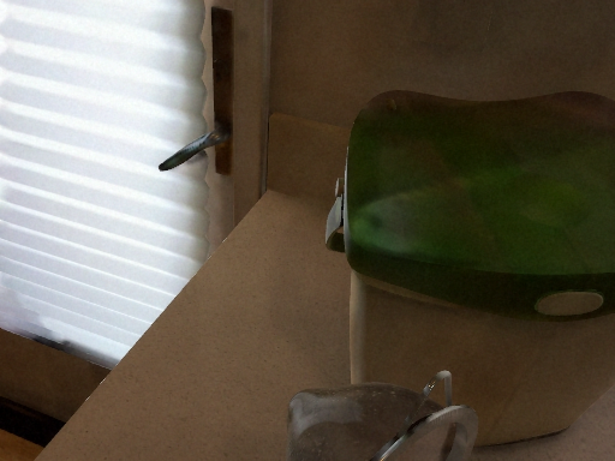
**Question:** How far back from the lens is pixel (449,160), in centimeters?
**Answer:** 45.0

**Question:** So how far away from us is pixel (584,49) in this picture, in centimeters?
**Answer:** 61.4

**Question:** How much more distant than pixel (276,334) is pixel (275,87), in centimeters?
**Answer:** 15.0

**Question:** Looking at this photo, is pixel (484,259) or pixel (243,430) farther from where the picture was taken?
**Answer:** pixel (243,430)

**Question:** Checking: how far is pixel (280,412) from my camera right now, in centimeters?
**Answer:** 53.6

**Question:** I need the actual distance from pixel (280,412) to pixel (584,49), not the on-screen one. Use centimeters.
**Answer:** 45.4

